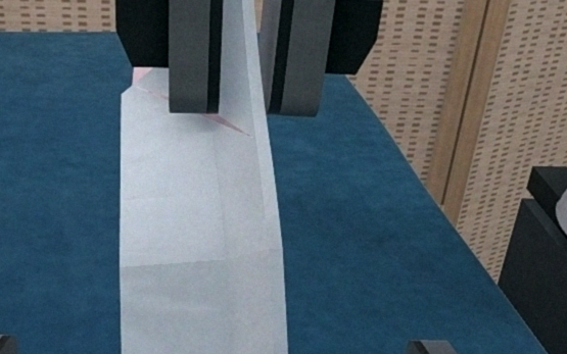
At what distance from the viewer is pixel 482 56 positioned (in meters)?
1.267

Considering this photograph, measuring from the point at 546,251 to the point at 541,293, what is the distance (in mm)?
31

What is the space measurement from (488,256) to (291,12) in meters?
1.494

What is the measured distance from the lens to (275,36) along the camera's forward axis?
0.326ft

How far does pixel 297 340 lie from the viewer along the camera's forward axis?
43.1 cm

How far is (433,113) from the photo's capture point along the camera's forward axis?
1328mm

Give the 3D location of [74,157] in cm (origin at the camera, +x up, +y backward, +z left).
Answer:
(1.5, -58.9, 16.2)

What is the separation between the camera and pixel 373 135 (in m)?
0.673

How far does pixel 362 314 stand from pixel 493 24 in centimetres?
89.1

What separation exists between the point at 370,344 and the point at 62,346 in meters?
0.168

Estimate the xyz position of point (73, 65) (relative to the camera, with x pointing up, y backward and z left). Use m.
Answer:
(0.110, -0.752, 0.208)

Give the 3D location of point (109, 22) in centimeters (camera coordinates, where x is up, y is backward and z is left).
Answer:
(23.3, -115.0, 26.2)

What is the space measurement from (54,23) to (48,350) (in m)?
0.830

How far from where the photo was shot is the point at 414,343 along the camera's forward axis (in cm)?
14.4

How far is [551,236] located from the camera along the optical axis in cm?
55.9

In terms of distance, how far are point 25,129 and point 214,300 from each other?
1.778 ft

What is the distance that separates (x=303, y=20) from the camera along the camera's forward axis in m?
0.096

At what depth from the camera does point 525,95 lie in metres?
1.357
